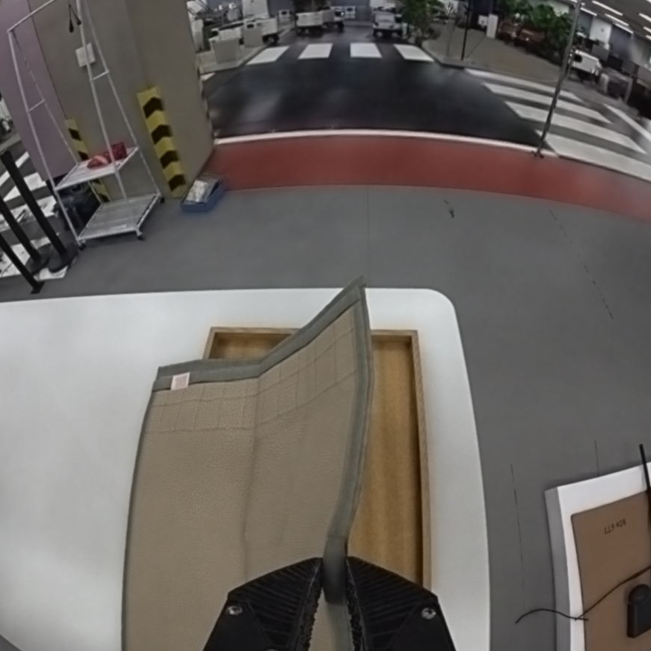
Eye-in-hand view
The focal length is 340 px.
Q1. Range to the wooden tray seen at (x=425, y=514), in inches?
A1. 11.2 in

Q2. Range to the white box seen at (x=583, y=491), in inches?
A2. 32.5 in

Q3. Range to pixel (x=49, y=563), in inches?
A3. 10.4 in

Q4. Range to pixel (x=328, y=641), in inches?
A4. 4.8 in

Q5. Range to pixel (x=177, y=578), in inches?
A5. 9.8 in

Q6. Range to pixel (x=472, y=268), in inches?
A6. 61.1 in

